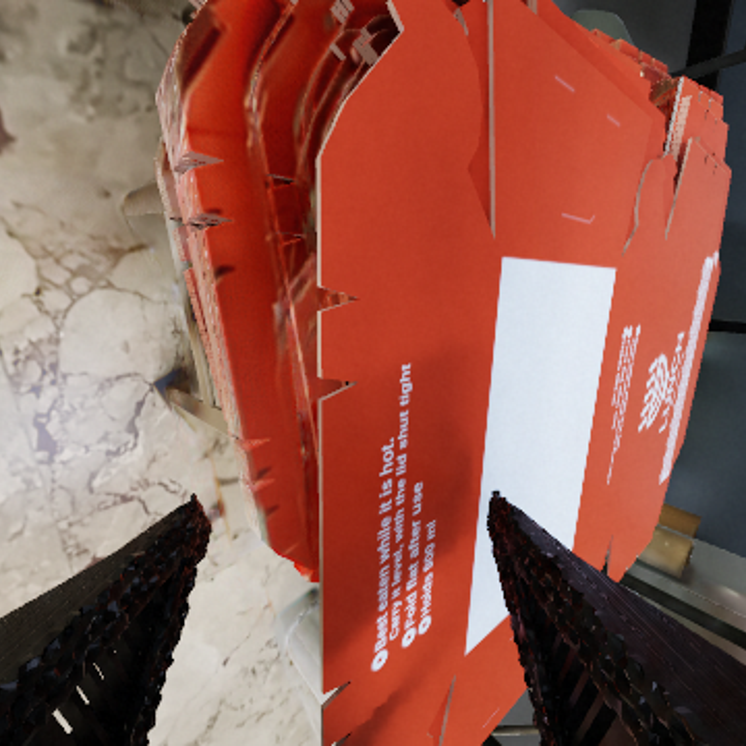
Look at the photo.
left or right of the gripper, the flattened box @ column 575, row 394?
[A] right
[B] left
A
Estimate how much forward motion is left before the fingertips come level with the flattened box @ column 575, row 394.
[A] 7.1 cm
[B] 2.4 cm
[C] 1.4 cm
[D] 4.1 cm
A
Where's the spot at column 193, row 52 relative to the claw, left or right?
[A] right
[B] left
B
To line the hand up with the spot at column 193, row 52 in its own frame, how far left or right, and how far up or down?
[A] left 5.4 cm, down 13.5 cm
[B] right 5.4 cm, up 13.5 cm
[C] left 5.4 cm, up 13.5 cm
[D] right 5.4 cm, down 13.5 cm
C
